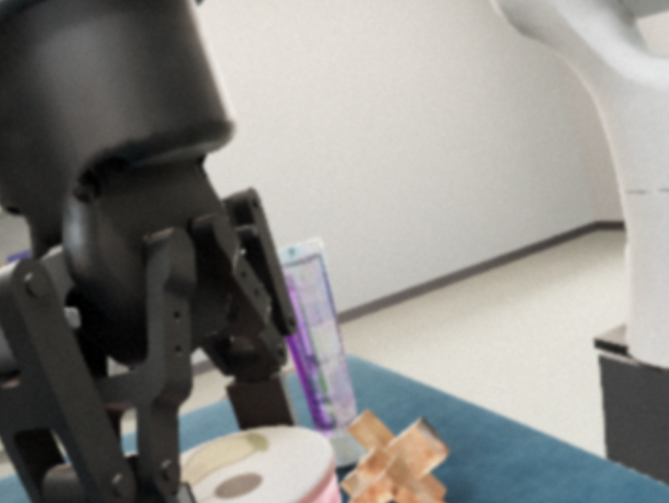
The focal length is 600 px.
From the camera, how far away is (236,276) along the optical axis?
0.605ft

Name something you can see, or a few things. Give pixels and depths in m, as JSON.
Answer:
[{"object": "wooden burr puzzle", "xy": [408, 459], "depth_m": 0.329}]

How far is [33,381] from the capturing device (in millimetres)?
107

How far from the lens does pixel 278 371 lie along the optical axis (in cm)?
22.1

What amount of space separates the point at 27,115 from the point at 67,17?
1.04 inches

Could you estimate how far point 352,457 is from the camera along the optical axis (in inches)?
16.59

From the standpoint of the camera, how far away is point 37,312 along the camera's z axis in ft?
0.353

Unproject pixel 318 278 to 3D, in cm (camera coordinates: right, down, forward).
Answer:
(-1.1, 1.9, 42.2)

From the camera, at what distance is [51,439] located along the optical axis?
0.124 metres

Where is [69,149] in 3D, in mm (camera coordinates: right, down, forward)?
(-61, -26, 130)

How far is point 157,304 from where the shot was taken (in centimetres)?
14.3

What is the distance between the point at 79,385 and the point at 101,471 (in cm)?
1.9

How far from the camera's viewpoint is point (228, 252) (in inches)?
7.01

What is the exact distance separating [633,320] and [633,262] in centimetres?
5.1
